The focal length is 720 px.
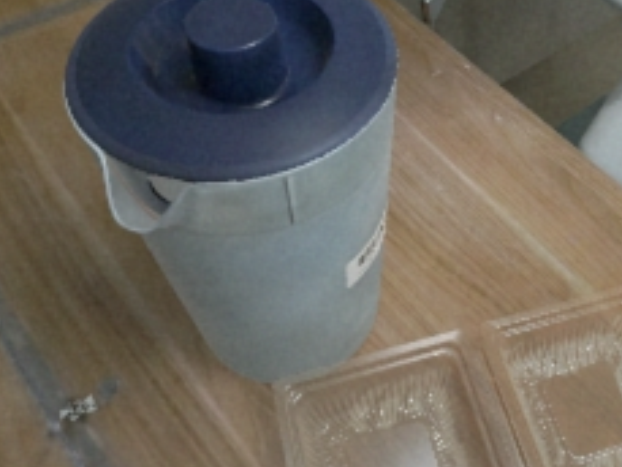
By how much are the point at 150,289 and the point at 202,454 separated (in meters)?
0.143

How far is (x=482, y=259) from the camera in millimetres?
593

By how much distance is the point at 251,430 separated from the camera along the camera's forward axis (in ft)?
1.756

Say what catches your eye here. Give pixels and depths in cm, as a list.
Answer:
- pitcher [281,313]: 44.1 cm

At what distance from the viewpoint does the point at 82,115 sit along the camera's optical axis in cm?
35.1

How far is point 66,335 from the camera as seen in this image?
0.594 metres

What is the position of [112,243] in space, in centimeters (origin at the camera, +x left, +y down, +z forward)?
(15.6, 0.5, 63.8)

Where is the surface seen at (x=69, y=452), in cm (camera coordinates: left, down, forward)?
(15.6, 14.5, 54.3)

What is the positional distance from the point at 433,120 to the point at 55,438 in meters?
0.401

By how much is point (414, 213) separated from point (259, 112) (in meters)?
0.315

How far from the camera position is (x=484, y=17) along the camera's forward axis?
1627 millimetres

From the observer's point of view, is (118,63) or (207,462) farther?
(207,462)

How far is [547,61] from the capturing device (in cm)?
194.3

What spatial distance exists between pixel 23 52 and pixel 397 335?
0.486 meters

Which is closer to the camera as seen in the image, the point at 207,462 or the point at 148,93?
the point at 148,93

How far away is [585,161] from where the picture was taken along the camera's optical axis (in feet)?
2.101

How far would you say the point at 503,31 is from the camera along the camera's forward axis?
170.9cm
